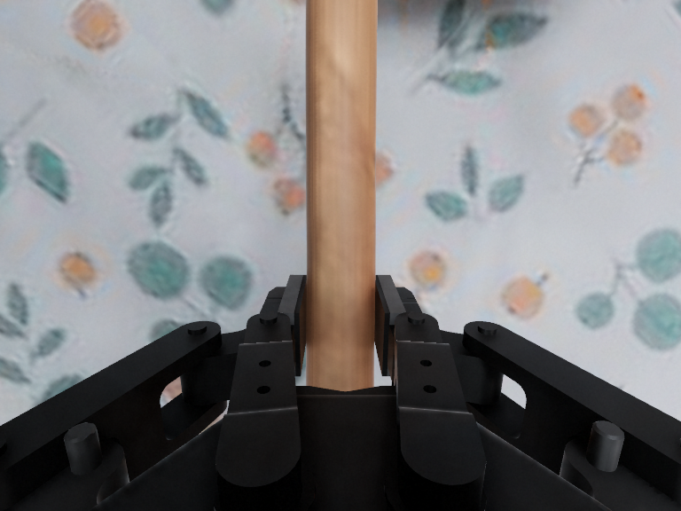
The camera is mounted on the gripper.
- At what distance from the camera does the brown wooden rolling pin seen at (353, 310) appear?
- 138 mm.
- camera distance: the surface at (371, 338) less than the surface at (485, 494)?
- No.
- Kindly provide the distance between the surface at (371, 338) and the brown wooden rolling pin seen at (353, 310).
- 14 mm.
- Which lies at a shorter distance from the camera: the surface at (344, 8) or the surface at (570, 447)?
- The surface at (570, 447).
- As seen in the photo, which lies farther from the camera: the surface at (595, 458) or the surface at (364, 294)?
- The surface at (364, 294).
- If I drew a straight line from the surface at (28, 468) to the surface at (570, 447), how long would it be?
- 98 mm.
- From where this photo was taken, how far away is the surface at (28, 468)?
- 67 mm.
